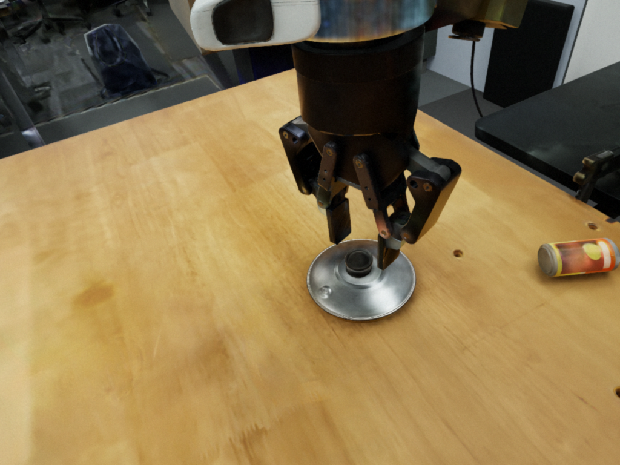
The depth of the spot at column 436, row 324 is 0.343 m.
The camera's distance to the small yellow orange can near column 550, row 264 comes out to 0.351 m.
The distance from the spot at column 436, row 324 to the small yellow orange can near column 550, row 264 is 0.107 m.
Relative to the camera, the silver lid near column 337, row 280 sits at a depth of 0.366 m.
